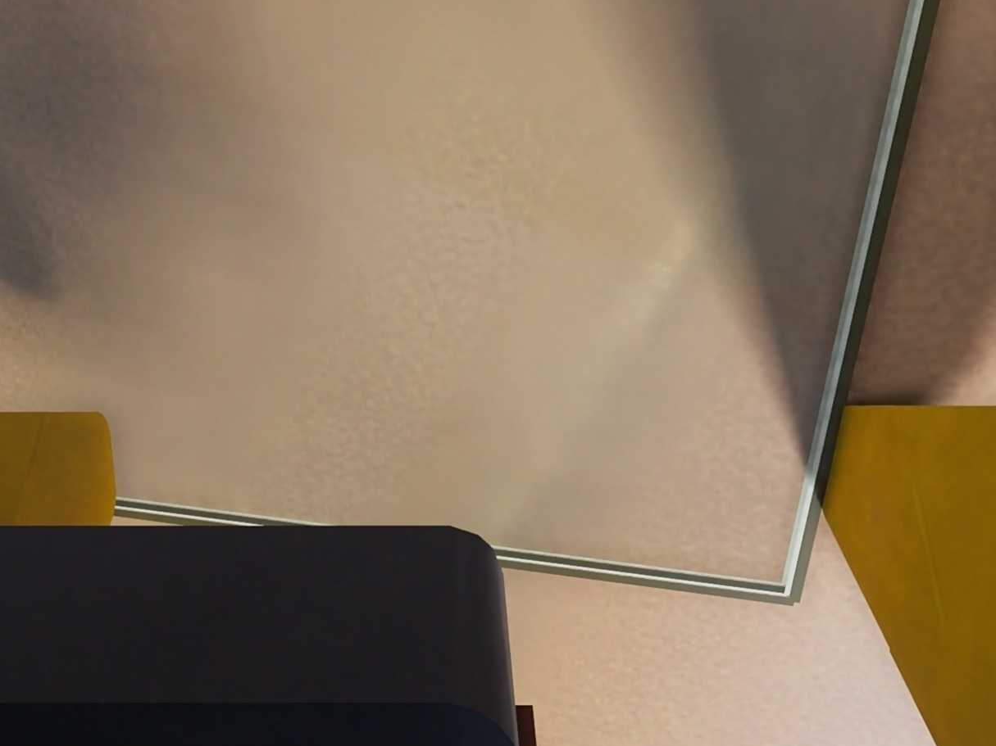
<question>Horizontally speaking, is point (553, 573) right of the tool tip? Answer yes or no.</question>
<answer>Yes</answer>
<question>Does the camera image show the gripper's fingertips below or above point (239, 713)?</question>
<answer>Above</answer>
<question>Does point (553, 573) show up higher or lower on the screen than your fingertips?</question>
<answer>Lower</answer>
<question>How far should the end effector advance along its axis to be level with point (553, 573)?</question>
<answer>7 millimeters</answer>
